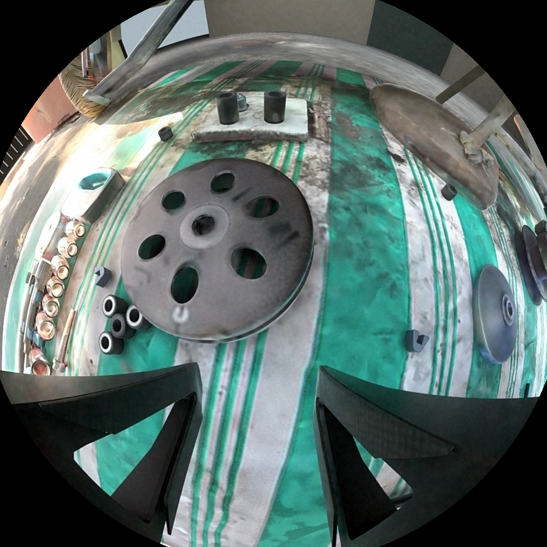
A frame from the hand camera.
**Which of these is closer to the viewer: the grey slider at <419, 342> or the flat whitish slab at <210, 127>?**
the grey slider

**So how far away from us is the grey clutch bell at <205, 243> in this picture?**
11.0cm

**Which is the far one, point <294, 118> or the dark grey hollow cylinder at <226, 98>?**
point <294, 118>

